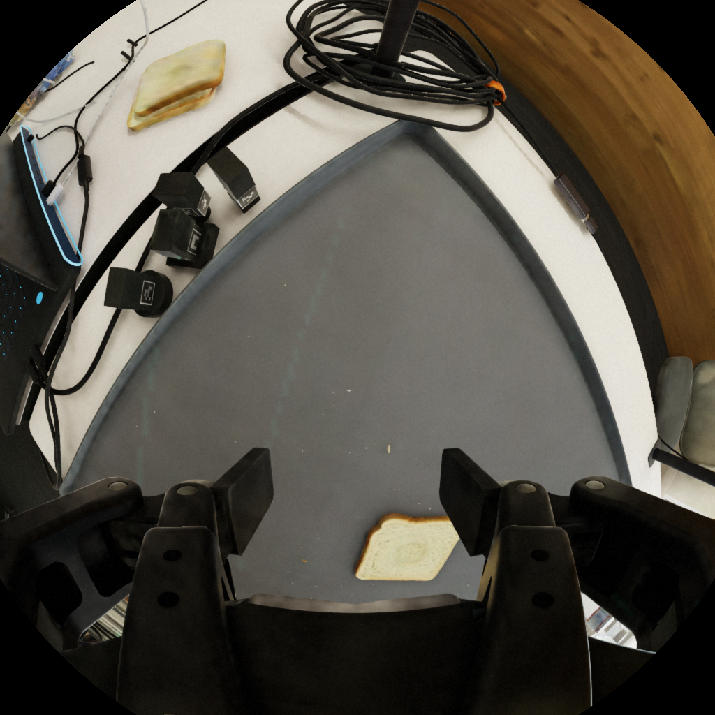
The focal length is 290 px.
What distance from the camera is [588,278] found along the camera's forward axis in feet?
0.91

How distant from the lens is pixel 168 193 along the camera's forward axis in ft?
0.51

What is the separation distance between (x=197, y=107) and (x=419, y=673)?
386 millimetres

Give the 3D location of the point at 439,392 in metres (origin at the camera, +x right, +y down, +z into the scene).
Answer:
(0.077, 0.033, 0.262)

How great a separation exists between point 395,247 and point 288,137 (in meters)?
0.16

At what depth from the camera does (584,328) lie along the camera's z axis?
0.928 ft

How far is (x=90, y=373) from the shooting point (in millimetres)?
204

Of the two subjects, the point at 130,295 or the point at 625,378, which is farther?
the point at 625,378

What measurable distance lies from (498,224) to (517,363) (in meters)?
0.14

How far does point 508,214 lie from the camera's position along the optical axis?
23.3 cm

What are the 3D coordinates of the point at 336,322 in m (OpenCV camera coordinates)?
(-0.018, -0.029, 0.244)

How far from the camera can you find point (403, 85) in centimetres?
20.3

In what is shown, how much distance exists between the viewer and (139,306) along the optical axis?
0.19 metres

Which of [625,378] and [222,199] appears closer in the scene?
[222,199]

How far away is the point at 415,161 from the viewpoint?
0.24 meters

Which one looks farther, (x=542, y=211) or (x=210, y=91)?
(x=542, y=211)

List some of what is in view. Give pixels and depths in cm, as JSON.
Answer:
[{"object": "black cable", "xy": [69, 319], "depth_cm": 19.4}, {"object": "bread slices", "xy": [176, 85], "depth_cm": 16.5}]

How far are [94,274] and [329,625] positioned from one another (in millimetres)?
358
